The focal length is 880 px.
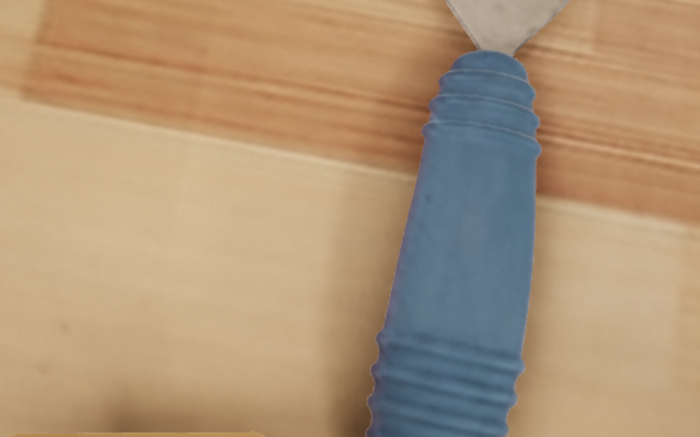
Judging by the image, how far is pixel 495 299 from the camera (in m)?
0.142

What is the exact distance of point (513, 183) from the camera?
0.149m

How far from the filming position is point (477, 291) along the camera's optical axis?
0.142 metres

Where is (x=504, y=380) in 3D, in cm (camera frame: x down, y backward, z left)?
(2.5, -14.2, -2.3)

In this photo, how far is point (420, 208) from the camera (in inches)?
5.78

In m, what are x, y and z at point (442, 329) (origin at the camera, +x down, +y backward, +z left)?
(0.017, -0.141, -0.014)

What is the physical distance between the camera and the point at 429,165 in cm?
15.0

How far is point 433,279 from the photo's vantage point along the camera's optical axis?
0.467 feet

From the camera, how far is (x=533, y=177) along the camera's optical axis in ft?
0.498

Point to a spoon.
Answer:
(465, 240)

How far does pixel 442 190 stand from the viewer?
147 millimetres
